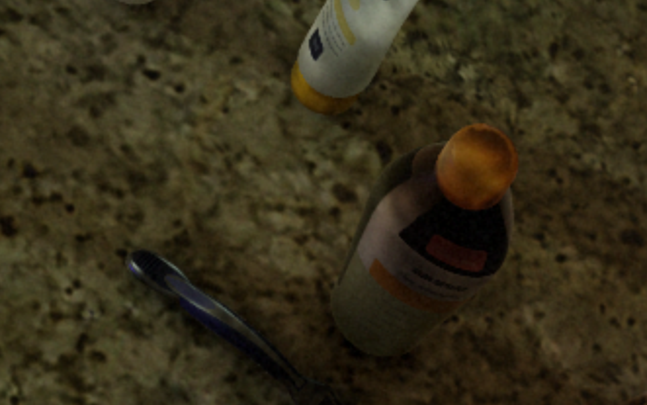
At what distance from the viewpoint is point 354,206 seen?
1598 millimetres

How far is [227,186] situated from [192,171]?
18 mm

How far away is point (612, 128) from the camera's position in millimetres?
1651

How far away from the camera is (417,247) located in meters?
1.456

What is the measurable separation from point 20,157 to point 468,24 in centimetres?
24.3

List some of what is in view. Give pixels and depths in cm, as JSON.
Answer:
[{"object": "razor", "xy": [204, 306], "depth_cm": 153.7}, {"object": "bottle", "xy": [452, 245], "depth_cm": 144.1}, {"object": "white lotion tube", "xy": [356, 36], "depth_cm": 153.9}]

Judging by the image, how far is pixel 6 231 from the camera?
1547 mm

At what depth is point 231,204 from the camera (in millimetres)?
1582

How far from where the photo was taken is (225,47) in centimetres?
161.6

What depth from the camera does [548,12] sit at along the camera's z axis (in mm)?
1670

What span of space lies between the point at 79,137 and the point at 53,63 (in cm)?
4.0

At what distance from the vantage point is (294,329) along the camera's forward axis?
5.129 feet

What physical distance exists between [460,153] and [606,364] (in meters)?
0.233

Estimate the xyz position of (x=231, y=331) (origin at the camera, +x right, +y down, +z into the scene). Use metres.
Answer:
(-0.042, 0.060, 1.531)

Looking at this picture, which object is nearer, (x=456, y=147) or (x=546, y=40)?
(x=456, y=147)

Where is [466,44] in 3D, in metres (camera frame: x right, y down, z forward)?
(0.071, -0.079, 1.650)
